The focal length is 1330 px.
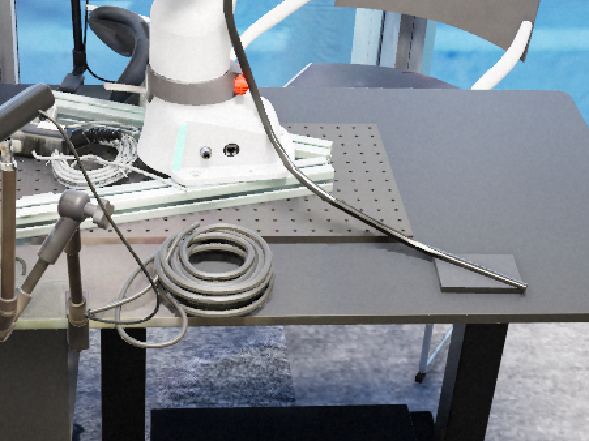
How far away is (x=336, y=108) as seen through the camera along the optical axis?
2.153 metres

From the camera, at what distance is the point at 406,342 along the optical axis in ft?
9.549

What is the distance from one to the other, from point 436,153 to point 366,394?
84.3 centimetres

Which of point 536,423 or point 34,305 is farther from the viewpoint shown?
point 536,423

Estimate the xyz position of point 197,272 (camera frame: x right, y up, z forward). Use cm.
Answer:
(-12.3, -6.6, 169.6)

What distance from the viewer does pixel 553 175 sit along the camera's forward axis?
2.033 metres

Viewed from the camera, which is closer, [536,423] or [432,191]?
[432,191]

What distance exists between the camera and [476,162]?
2.048 metres

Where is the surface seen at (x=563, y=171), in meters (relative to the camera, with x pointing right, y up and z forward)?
(0.413, 0.075, 2.045)

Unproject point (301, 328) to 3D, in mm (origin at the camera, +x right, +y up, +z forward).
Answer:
(14, -237, 2926)

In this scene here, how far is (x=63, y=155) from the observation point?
1899mm

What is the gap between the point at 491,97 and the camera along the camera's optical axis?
2225mm

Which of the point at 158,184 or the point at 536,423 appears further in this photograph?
the point at 536,423

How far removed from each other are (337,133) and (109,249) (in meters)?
0.453

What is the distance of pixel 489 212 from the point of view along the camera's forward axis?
193.6 centimetres

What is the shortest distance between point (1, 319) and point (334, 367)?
1417 millimetres

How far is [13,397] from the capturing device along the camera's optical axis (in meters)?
1.775

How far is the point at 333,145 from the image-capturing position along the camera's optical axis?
2.033 meters

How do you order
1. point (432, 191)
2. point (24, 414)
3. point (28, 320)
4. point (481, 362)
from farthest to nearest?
point (481, 362) → point (432, 191) → point (24, 414) → point (28, 320)

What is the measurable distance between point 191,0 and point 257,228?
323mm

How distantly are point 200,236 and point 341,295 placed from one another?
202 mm

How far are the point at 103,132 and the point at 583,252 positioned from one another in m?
0.702

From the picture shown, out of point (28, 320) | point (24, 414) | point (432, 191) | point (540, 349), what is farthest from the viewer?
point (540, 349)
